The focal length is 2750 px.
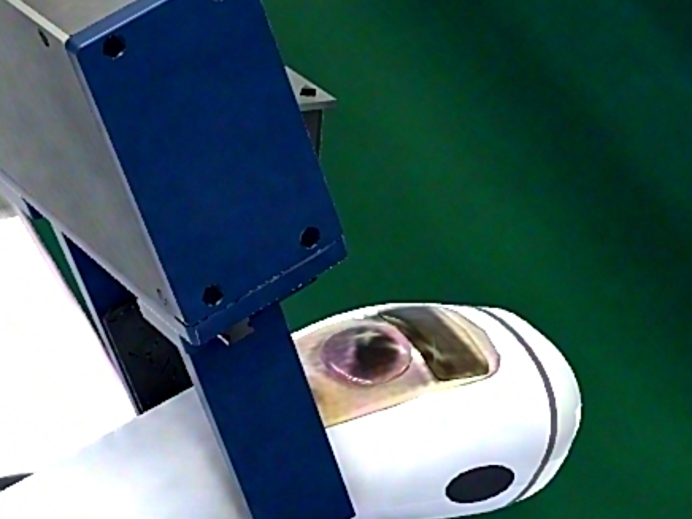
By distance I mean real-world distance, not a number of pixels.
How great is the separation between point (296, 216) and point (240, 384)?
0.242ft

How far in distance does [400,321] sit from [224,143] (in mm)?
161

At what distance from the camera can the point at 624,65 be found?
110.3cm

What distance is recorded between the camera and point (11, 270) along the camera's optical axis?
950 millimetres

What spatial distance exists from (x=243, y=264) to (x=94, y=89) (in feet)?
0.199

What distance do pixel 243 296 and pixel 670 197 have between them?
432 millimetres

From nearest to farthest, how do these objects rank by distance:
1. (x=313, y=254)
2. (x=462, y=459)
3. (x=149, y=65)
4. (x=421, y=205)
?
(x=149, y=65), (x=313, y=254), (x=462, y=459), (x=421, y=205)

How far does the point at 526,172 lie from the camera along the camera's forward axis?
1.039m

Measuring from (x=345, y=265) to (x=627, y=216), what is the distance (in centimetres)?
11.5

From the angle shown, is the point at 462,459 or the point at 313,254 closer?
the point at 313,254

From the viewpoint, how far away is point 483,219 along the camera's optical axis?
1.013 metres

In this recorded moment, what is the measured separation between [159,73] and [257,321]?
10.4 centimetres

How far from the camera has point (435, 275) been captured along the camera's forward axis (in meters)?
0.985

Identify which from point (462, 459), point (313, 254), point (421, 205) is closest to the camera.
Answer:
point (313, 254)

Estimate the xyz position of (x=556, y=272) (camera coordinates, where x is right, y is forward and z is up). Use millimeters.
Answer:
(76, 994, -5)

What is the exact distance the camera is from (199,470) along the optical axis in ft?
2.369

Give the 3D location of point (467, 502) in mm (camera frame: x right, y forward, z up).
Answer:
(33, 752, -67)

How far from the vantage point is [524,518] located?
891 mm

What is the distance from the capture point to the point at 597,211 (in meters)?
1.025

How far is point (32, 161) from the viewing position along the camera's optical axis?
0.675m

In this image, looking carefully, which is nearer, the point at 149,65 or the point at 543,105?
the point at 149,65

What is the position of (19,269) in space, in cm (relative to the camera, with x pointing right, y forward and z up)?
(-11.2, 95.1, -0.3)

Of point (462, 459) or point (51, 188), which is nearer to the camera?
point (51, 188)
